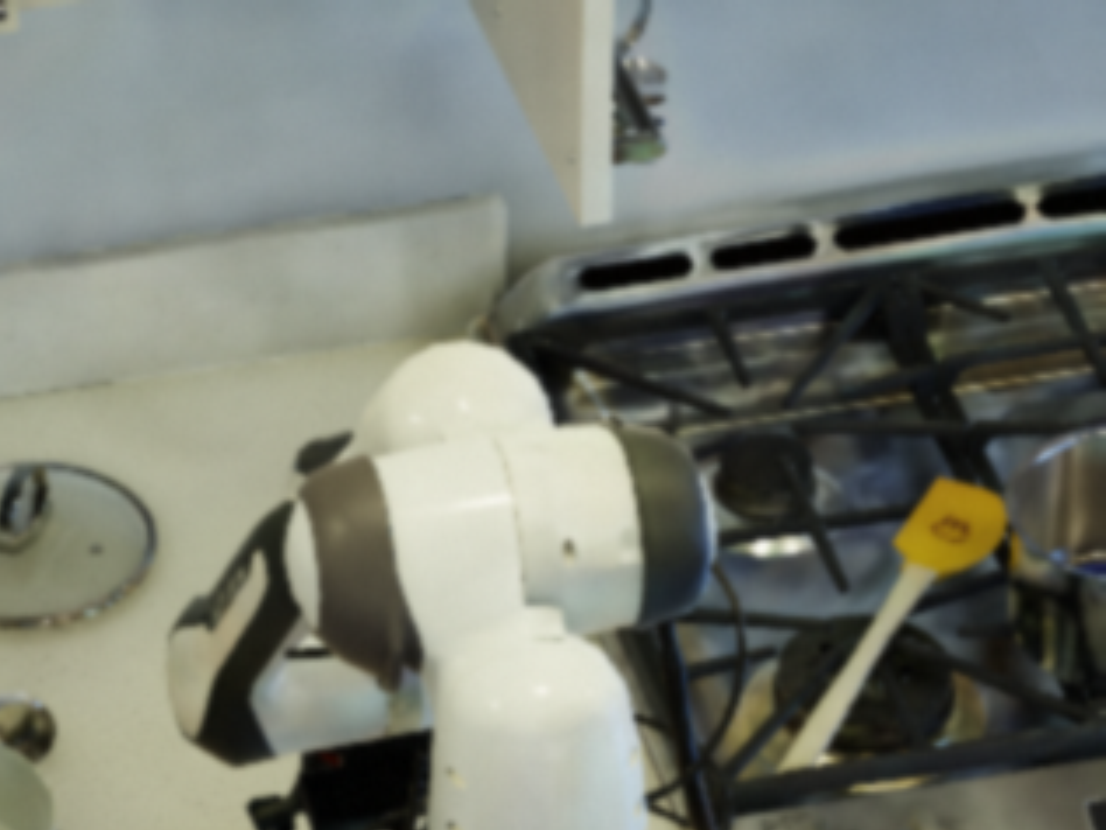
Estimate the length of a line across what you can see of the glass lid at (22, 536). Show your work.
Actual span ≈ 11.6 cm
Edge pixels: (22, 462), (22, 629)
Apparent span = 629 - 462 = 167 px
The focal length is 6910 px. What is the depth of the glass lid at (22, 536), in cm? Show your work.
Distance = focal length * actual span / apparent span = 6910 * 11.6 / 167 = 480.0 cm
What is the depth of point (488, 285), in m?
4.80
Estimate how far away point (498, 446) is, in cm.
351.6
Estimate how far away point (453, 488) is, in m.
3.49
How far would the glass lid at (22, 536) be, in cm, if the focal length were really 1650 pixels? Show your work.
Distance = focal length * actual span / apparent span = 1650 * 11.6 / 167 = 114.6 cm
